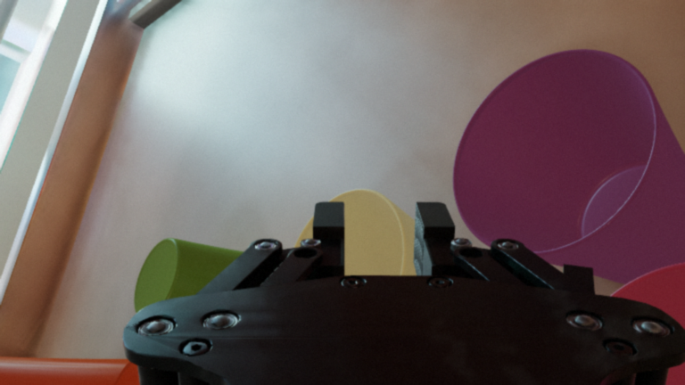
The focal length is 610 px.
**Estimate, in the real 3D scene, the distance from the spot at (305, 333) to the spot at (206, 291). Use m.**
Around 0.03 metres.

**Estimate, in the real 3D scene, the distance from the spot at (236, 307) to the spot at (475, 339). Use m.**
Around 0.04 metres.

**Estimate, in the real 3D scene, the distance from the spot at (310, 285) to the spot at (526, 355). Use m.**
Around 0.04 metres.

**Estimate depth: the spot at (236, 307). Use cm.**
10 centimetres, roughly.

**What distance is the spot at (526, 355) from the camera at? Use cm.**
I'd say 9 centimetres.

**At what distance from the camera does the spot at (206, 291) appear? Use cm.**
Approximately 12 centimetres.

